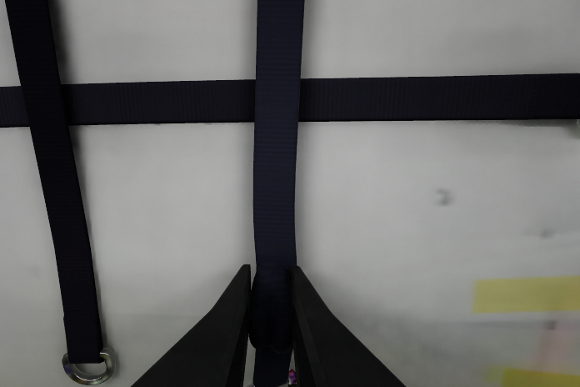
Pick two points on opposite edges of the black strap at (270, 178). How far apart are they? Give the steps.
Physical size ≈ 1.6 cm
Endpoints: (253, 178), (295, 179)
Size in pixels = √((295 − 253)² + (179 − 178)²) = 42 px
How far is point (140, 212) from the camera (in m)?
0.115
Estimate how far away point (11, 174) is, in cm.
11.5
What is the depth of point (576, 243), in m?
0.109
